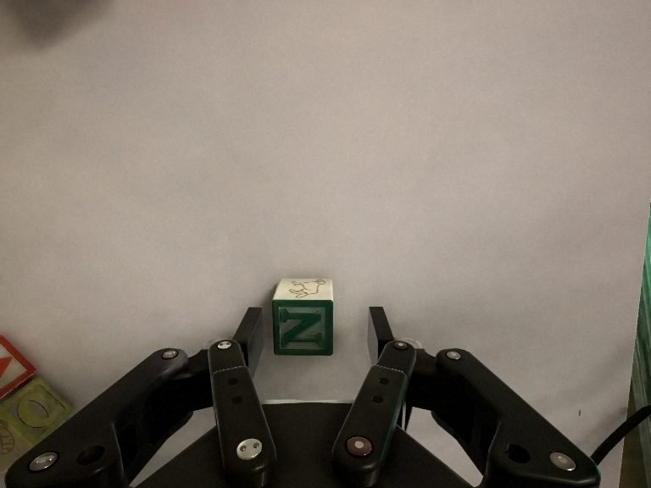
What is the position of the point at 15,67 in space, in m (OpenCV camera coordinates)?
(-0.152, -0.087, 0.174)

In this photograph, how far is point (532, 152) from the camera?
0.596 feet

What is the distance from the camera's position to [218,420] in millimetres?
94

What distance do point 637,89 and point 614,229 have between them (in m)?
0.070

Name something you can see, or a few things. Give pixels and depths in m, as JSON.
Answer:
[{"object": "letter block", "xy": [311, 323], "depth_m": 0.171}]

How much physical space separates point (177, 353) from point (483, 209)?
16.1cm

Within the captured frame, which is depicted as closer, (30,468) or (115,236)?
(30,468)

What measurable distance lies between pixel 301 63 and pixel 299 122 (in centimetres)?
2.7

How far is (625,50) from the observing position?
0.170 metres

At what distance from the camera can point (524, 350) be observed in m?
0.208

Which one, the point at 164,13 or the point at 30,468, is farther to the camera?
the point at 164,13

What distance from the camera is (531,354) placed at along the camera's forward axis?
0.685 ft

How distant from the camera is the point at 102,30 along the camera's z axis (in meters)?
0.170

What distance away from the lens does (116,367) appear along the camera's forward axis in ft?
0.699

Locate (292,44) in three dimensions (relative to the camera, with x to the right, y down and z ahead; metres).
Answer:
(-0.016, -0.096, 0.170)

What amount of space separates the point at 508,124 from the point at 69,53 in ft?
0.716

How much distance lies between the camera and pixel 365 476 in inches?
3.10

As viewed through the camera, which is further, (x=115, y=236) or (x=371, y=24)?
(x=115, y=236)
